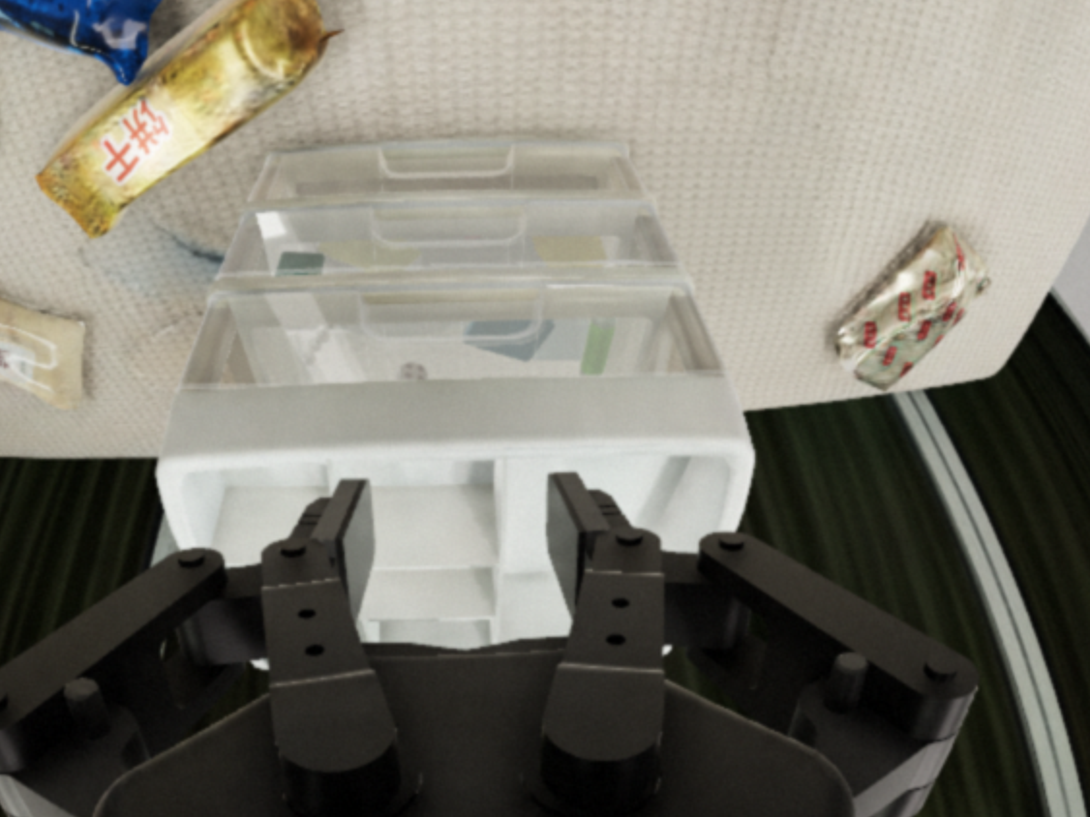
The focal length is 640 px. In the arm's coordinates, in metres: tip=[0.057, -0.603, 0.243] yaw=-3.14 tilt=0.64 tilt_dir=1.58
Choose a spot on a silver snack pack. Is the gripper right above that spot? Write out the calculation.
Silver snack pack: at (949, 285)
Going straight down, the gripper lands at: (445, 89)
Offset right in the picture ≈ 0.375 m
Offset up in the picture ≈ -0.110 m
Picture right, in the arm's axes = (cos(yaw), sin(yaw)) = (cos(-3.14), sin(-3.14)) = (-1.000, -0.002)
Picture up, in the arm's axes = (-sin(yaw), cos(yaw)) = (0.002, -1.000)
Move = offset right × picture right + offset up × picture up = 0.375 × (-1.000, -0.002) + (-0.110) × (0.002, -1.000) = (-0.375, 0.109) m
Goal = tip + move = (0.057, -0.603) + (-0.375, 0.109) = (-0.318, -0.494) m
Length of the move = √((-0.375)² + 0.109²) = 0.391 m
Lined up (within 0.02 m)? 0.391 ≥ 0.02, so no
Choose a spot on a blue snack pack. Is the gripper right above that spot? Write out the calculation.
Blue snack pack: at (88, 12)
Going straight down, the gripper lands at: (445, 89)
Offset right in the picture ≈ -0.172 m
Offset up in the picture ≈ 0.077 m
Picture right, in the arm's axes = (cos(yaw), sin(yaw)) = (cos(-3.14), sin(-3.14)) = (-1.000, -0.002)
Picture up, in the arm's axes = (-sin(yaw), cos(yaw)) = (0.002, -1.000)
Move = offset right × picture right + offset up × picture up = -0.172 × (-1.000, -0.002) + 0.077 × (0.002, -1.000) = (0.172, -0.077) m
Goal = tip + move = (0.057, -0.603) + (0.172, -0.077) = (0.229, -0.680) m
Length of the move = √(0.172² + (-0.077)²) = 0.188 m
Lined up (within 0.02 m)? 0.188 ≥ 0.02, so no
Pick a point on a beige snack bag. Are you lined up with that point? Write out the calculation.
Beige snack bag: at (10, 339)
Going straight down, the gripper lands at: (445, 89)
Offset right in the picture ≈ -0.349 m
Offset up in the picture ≈ -0.154 m
Picture right, in the arm's axes = (cos(yaw), sin(yaw)) = (cos(-3.14), sin(-3.14)) = (-1.000, -0.002)
Picture up, in the arm's axes = (-sin(yaw), cos(yaw)) = (0.002, -1.000)
Move = offset right × picture right + offset up × picture up = -0.349 × (-1.000, -0.002) + (-0.154) × (0.002, -1.000) = (0.349, 0.155) m
Goal = tip + move = (0.057, -0.603) + (0.349, 0.155) = (0.406, -0.448) m
Length of the move = √(0.349² + 0.155²) = 0.382 m
Lined up (within 0.02 m)? 0.382 ≥ 0.02, so no
